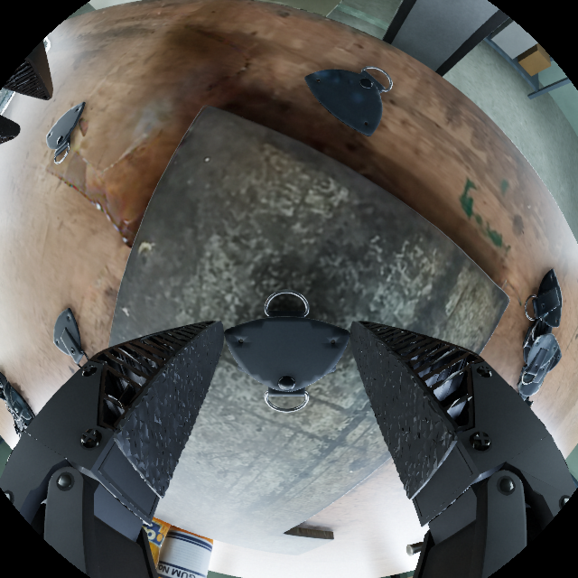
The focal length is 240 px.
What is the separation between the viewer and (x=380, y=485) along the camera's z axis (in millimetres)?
176

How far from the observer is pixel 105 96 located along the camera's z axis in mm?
101

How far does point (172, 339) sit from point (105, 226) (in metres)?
0.115

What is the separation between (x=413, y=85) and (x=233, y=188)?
13.7cm

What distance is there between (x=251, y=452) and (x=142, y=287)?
13.1cm

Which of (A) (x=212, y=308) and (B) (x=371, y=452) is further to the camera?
(B) (x=371, y=452)

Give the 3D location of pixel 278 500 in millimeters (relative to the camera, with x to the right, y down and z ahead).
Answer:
(-9, 192, 159)

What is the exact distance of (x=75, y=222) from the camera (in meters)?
0.122

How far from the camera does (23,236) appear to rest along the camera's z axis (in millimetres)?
122

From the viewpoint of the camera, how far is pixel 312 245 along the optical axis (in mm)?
112

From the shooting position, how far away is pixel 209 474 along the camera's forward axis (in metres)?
0.151

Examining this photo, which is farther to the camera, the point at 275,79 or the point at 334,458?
the point at 334,458

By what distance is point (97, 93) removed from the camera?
9.9 cm

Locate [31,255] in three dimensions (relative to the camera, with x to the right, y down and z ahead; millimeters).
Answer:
(-232, -30, 126)

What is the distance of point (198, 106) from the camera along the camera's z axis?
10.8 cm

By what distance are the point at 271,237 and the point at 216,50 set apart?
0.139m
